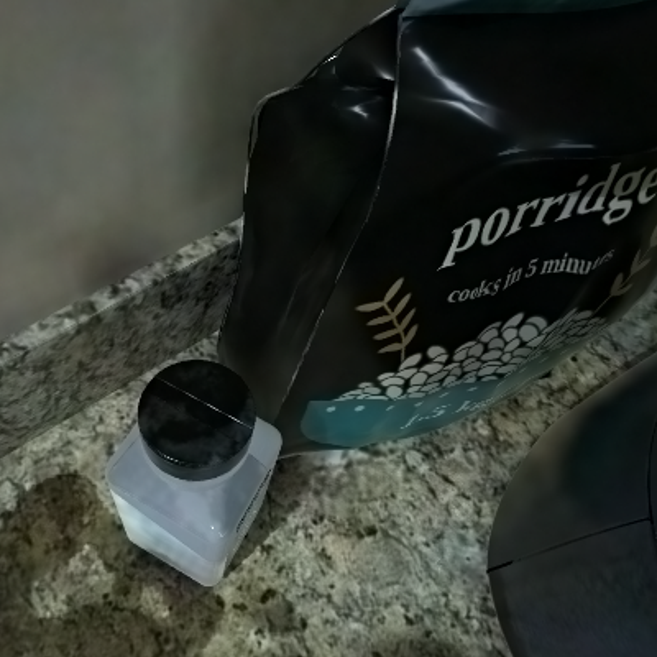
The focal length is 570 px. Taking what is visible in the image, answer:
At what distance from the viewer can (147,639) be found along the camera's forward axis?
0.340 m

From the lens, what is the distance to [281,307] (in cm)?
35.8

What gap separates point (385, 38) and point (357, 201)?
0.063 m

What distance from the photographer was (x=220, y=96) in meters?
0.325

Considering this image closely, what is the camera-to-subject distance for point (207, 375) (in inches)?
10.16

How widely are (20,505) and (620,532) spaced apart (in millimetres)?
361

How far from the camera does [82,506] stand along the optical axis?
37.6cm

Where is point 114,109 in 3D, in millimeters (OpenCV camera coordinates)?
(-107, -107, 278)

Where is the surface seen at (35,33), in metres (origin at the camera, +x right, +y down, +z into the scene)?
(-0.120, -0.118, 0.226)

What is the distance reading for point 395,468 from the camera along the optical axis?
17.59 inches

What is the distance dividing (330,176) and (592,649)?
0.886ft

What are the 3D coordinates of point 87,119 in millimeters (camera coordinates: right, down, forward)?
(-118, -100, 270)

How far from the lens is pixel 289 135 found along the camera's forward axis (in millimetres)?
273

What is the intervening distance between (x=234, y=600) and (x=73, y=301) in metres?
0.224

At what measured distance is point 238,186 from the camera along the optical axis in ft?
1.295

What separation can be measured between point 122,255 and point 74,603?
0.228m

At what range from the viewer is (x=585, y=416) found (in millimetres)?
395

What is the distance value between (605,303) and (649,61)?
0.515ft
